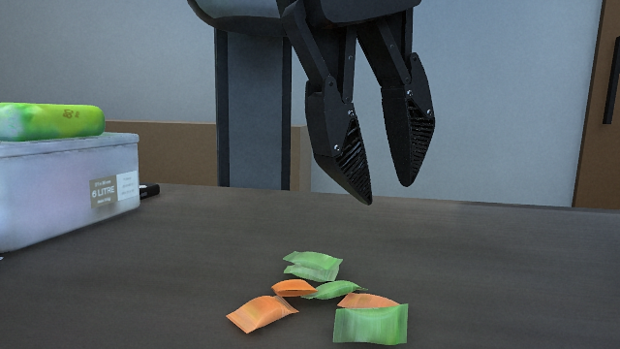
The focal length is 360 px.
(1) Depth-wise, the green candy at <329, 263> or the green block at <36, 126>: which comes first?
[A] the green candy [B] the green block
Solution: A
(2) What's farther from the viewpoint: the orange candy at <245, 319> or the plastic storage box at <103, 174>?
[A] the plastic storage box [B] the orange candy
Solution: A
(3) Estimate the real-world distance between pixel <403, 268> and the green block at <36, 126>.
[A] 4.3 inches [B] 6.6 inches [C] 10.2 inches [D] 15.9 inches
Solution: D
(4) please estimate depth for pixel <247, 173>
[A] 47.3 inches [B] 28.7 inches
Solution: B
